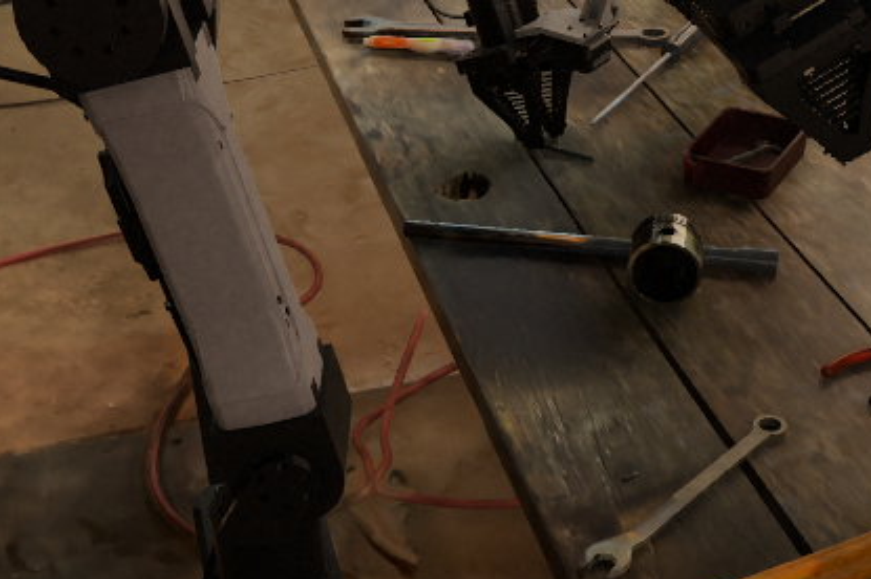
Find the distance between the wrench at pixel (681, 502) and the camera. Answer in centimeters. Depth: 90.1 cm.
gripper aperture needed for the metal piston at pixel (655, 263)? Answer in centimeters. 5.5 cm
